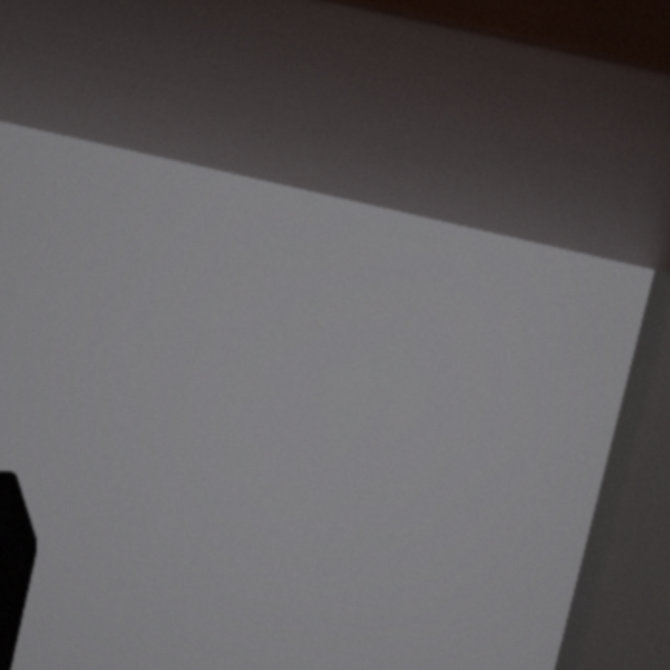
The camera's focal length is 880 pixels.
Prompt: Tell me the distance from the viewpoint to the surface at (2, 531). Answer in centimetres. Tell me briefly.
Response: Along the camera's viewing axis, the surface at (2, 531) is 11.2 cm out.

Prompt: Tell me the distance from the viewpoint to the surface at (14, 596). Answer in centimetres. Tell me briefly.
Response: Along the camera's viewing axis, the surface at (14, 596) is 11.5 cm out.

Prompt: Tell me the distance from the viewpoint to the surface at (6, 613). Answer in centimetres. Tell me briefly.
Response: Along the camera's viewing axis, the surface at (6, 613) is 11.2 cm out.

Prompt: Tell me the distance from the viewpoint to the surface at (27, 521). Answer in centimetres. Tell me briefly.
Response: Along the camera's viewing axis, the surface at (27, 521) is 12.0 cm out.

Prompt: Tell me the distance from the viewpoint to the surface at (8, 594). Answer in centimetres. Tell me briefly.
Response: Along the camera's viewing axis, the surface at (8, 594) is 11.3 cm out.

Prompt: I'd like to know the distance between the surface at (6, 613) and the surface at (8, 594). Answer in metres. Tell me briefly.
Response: distance from the surface at (6, 613) to the surface at (8, 594) is roughly 0.002 m

